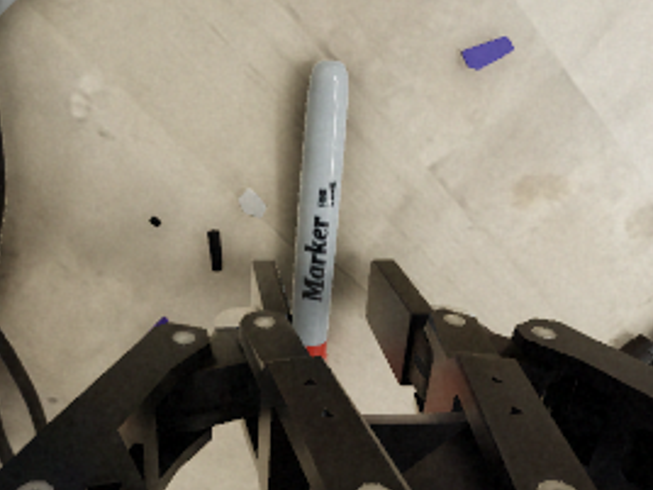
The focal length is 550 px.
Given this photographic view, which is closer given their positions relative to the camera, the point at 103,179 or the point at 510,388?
the point at 510,388

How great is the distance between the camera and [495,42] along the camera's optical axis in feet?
0.538

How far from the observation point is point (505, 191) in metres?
0.184

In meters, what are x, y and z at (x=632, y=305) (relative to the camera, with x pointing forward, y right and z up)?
(0.211, 0.105, -0.022)

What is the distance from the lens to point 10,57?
14.0 centimetres

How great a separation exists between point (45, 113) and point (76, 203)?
0.027 meters

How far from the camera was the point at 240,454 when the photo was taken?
0.203m

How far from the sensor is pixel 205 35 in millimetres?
149

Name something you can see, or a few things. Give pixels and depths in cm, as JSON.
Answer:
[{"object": "marker", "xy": [315, 323], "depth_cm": 17.4}]

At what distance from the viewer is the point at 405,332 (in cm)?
14.4

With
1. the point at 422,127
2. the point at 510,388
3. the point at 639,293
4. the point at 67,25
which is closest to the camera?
the point at 510,388

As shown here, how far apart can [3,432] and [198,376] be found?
0.109 meters

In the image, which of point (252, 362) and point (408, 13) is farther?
point (408, 13)

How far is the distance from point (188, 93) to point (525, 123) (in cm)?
10.1

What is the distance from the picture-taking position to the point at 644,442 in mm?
121

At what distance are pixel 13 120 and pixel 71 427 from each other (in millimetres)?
100

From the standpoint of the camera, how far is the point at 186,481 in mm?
203

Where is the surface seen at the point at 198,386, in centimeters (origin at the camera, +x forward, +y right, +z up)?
(11.4, -2.8, -3.0)
